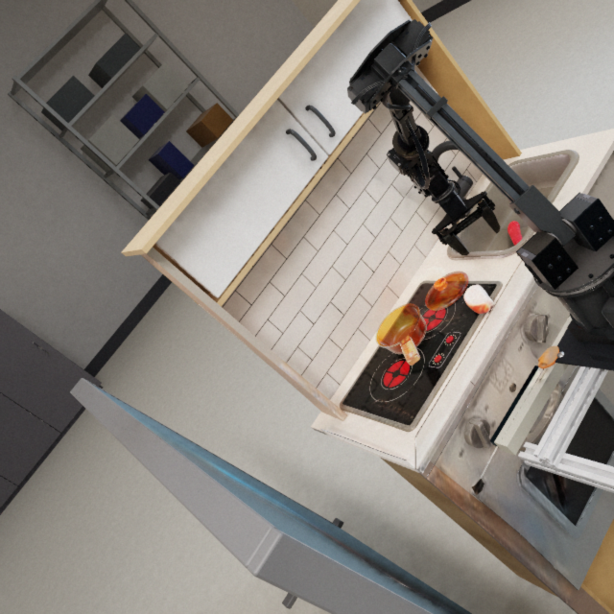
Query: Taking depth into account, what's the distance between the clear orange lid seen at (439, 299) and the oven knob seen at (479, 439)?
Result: 9.9 inches
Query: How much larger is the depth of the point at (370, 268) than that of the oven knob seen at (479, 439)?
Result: 9.5 inches
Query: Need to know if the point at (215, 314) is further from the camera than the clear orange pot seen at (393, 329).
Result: nope
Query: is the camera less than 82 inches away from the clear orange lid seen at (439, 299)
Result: yep
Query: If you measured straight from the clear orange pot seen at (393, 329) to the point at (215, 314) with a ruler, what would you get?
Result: 12.5 inches
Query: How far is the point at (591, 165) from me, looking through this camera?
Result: 39.6 inches
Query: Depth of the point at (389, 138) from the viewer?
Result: 44.4 inches
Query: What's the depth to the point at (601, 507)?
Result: 40.6 inches
